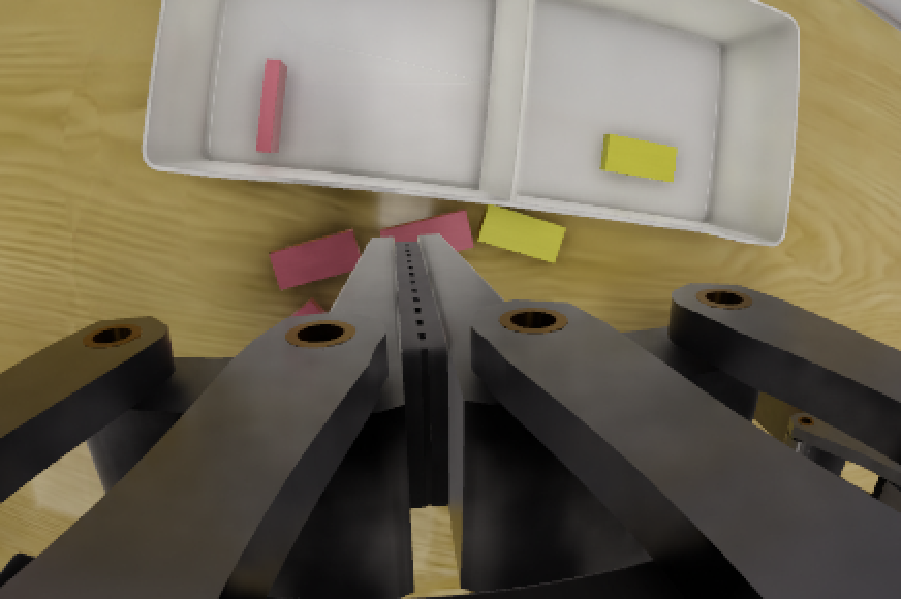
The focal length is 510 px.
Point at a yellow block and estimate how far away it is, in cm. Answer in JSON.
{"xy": [635, 160], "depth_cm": 25.5}
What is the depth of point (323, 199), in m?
0.263
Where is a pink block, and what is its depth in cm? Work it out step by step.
Pixel: (342, 255)
Edge pixels: (274, 271), (357, 247)
Apparent size = sqrt((357 - 274)^2 + (271 - 247)^2) = 86 px
True size ≈ 4.5 cm
Distance from the camera = focal length * true size / apparent size = 510 * 4.5 / 86 = 26.7 cm
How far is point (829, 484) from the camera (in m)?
0.016
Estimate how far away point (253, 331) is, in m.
0.273
